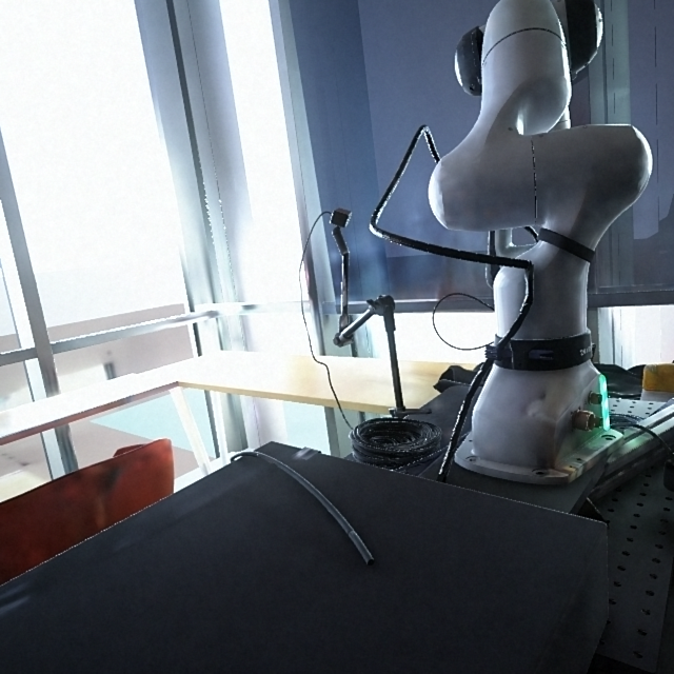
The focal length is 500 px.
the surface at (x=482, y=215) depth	0.618 m
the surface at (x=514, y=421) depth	0.579 m
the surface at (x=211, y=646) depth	0.328 m
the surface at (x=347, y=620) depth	0.332 m
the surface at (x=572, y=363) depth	0.603 m
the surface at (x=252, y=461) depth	0.599 m
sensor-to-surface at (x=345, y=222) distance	1.108 m
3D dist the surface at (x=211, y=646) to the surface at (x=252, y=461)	0.277 m
